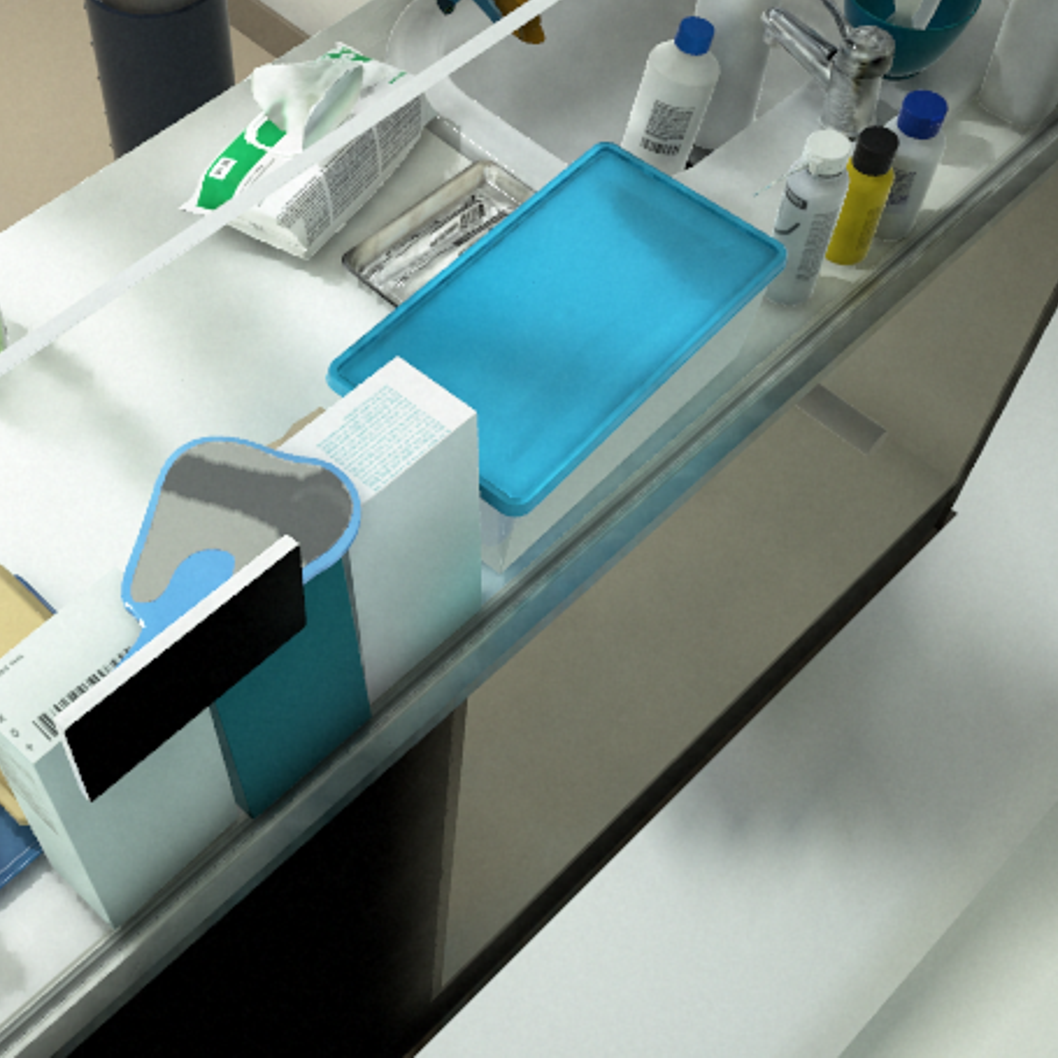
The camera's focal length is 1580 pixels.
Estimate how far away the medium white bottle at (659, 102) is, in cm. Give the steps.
True span ≈ 6.7 cm
Endpoints: (637, 94), (701, 118)
Apparent span = √((701 - 637)² + (118 - 94)²) = 68 px
Depth = focal length × true span / apparent span = 1580 × 6.7 / 68 = 155.7 cm
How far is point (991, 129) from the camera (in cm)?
150.4
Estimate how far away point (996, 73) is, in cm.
147.5
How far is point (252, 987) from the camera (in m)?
1.279
